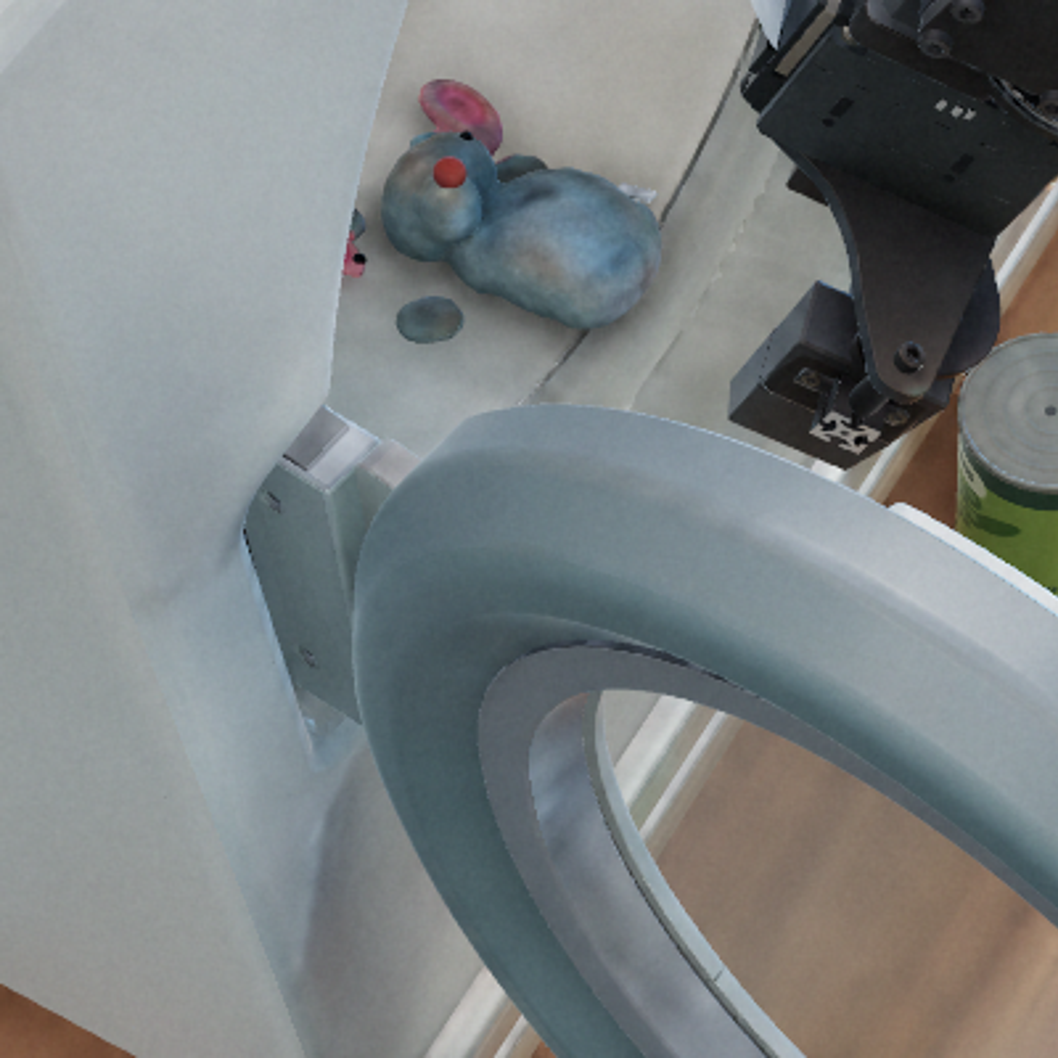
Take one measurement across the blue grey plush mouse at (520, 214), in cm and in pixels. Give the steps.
True size ~ 5.9 cm
Endpoints: (403, 153), (652, 282)
Apparent size = sqrt((652 - 403)**2 + (282 - 153)**2) = 280 px
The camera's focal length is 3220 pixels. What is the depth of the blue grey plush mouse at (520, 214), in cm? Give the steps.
Depth = focal length * true size / apparent size = 3220 * 5.9 / 280 = 67.8 cm
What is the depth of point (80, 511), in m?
0.446
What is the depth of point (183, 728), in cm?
50.0
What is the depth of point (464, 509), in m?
0.443
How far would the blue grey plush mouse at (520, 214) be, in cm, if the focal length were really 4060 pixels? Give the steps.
Depth = focal length * true size / apparent size = 4060 * 5.9 / 280 = 85.5 cm
